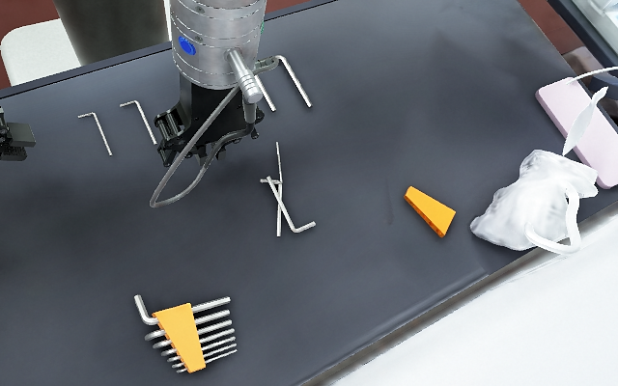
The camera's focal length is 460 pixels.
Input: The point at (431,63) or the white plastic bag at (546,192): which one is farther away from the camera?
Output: Of the pair the point at (431,63) and the white plastic bag at (546,192), the one farther out is the point at (431,63).
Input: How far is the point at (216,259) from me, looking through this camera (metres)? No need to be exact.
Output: From the lens, the point at (216,259) is about 0.45m away.
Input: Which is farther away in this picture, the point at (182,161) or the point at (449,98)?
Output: From the camera's viewpoint, the farther of the point at (182,161) and the point at (449,98) is the point at (449,98).
